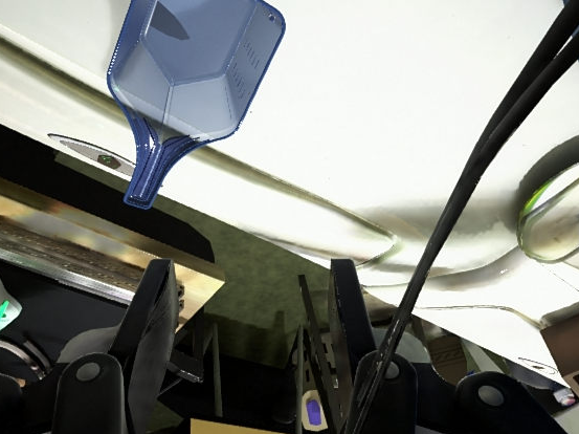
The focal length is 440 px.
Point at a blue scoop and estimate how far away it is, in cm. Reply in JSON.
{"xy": [212, 23], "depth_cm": 25.2}
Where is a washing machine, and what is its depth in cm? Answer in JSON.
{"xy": [93, 128], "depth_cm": 31.3}
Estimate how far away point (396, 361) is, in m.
0.090
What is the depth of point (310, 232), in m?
0.420
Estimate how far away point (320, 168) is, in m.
0.327
